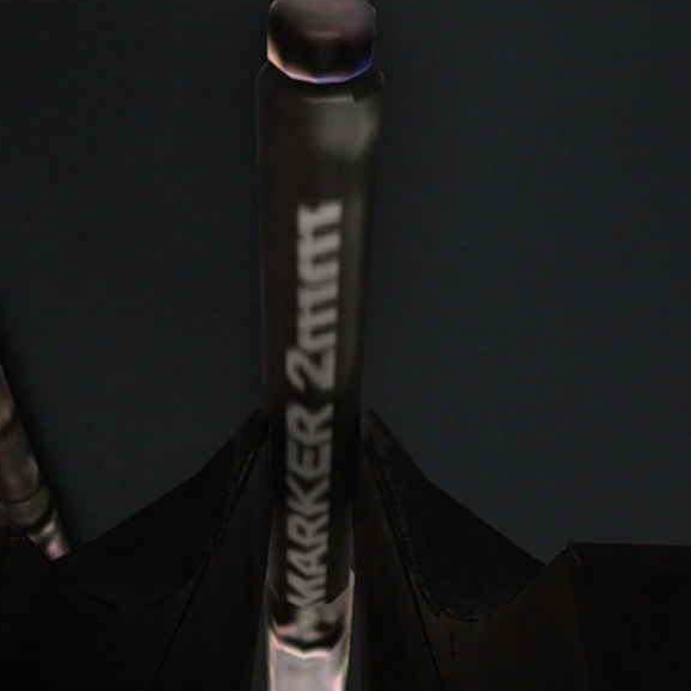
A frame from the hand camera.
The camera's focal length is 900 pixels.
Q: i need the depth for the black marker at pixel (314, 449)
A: 13.5cm
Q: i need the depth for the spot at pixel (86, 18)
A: 12.8cm
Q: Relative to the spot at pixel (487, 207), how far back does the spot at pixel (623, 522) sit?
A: 5.5cm
